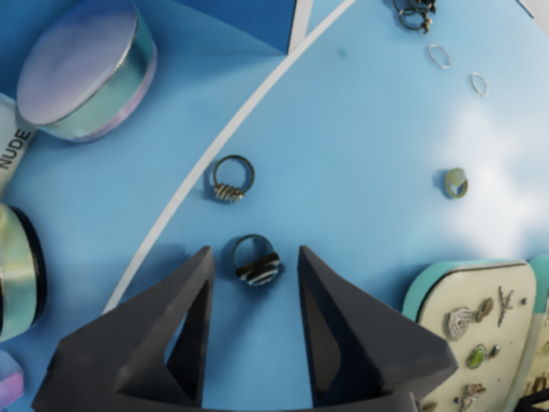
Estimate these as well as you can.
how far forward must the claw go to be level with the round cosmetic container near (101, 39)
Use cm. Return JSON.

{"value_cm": 1.7}

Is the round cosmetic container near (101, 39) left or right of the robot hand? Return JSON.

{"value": "left"}

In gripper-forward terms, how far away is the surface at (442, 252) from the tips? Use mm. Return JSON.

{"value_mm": 6}

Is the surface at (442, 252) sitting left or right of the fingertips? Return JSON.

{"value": "right"}

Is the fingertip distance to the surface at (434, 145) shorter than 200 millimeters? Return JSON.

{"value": true}

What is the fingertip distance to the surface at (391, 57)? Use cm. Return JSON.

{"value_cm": 14.2}

